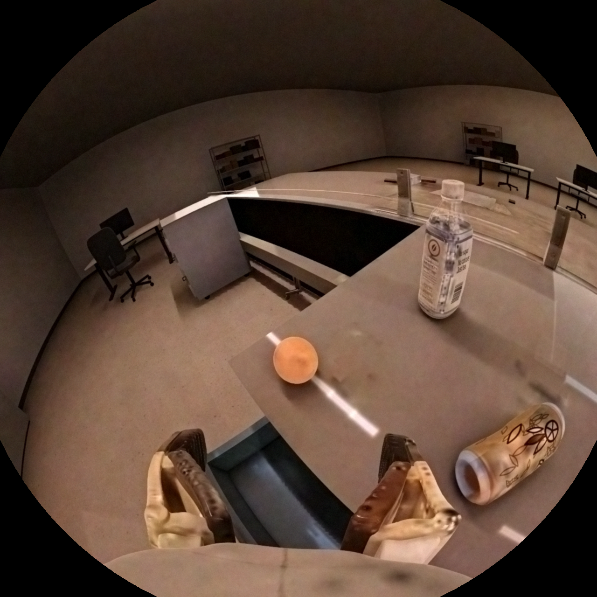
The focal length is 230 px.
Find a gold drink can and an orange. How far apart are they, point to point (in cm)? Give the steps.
Gold drink can: pixel (496, 464), depth ~ 9.4 cm
Orange: pixel (294, 350), depth ~ 25.1 cm
Difference across the image ~ 17.4 cm
Depth difference = 25.1 - 9.4 = 15.7 cm
Total distance = sqrt(difference across the image**2 + depth difference**2) = sqrt(17.4**2 + 15.7**2) = 23.4 cm
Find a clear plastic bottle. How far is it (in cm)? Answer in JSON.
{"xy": [442, 255], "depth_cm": 23.8}
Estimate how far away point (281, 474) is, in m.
0.349
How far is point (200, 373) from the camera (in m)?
1.434
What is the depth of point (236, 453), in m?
0.355
